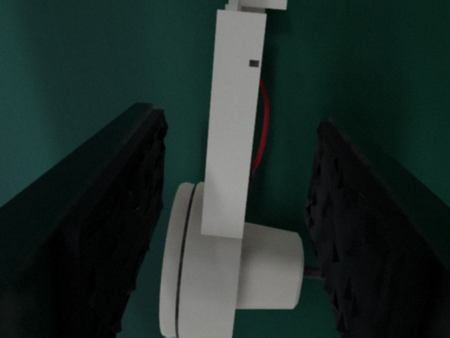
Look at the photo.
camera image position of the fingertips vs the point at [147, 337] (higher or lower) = higher
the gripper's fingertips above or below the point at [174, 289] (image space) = above
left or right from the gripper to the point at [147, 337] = left
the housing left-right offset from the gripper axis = 4 mm to the left
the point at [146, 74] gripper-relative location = 31 mm to the left; 9 mm up; 65 mm forward
